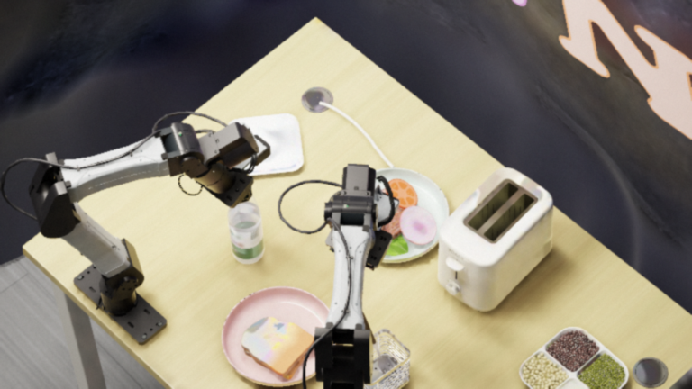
> How far off is the onion slice @ (423, 227) from whoever took this picture (metres)?
4.50
> Work out how far the point at (169, 158) is from the bread slice @ (285, 346). (in metres)
0.47
> Work out how far the point at (210, 152) is from the camera's viewpoint. (in metres)
4.13
> Checking: how far is the clear water bottle @ (241, 243) from my camera right now (metres)?
4.42
> what depth is the point at (169, 158) at
(in metres)
4.08
> Measure the straight-line distance from the clear water bottle @ (241, 243) to the white toaster @ (484, 228). (in metres)
0.46
> Range to the silver wire cutlery holder @ (404, 372) (metres)?
4.28
> Of the point at (528, 220) and the point at (30, 289), which lies nearer to the camera?
point at (528, 220)
